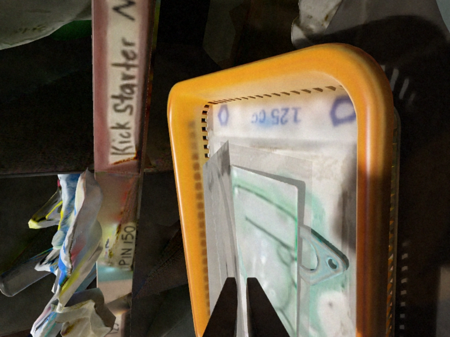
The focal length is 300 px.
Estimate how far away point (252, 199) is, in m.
0.222
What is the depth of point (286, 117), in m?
0.188
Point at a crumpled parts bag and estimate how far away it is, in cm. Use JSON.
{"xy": [75, 265], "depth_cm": 24.4}
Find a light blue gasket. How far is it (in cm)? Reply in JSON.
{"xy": [326, 272], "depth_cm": 17.7}
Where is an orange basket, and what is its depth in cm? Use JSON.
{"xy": [306, 67], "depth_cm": 12.8}
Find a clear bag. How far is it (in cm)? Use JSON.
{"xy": [227, 247], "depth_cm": 13.7}
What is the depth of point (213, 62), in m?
0.572
